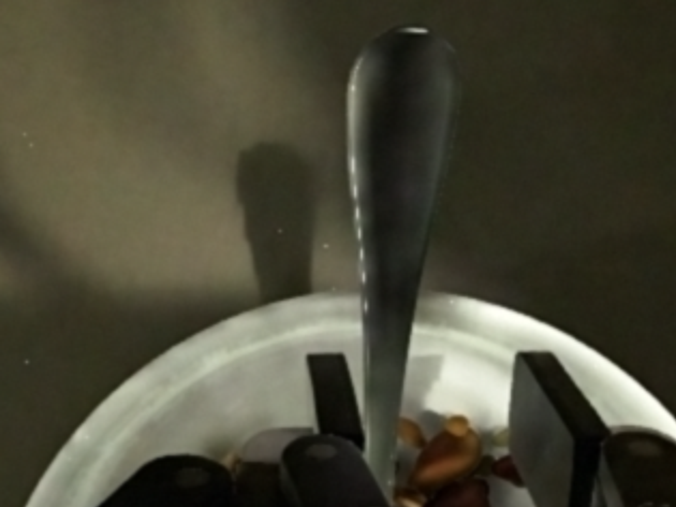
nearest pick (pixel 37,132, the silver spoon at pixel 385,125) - the silver spoon at pixel 385,125
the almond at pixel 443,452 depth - 8.8 inches
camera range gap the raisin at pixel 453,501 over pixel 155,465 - 4.1 inches
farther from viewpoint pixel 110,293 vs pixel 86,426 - pixel 110,293
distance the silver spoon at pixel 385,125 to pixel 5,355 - 5.4 inches
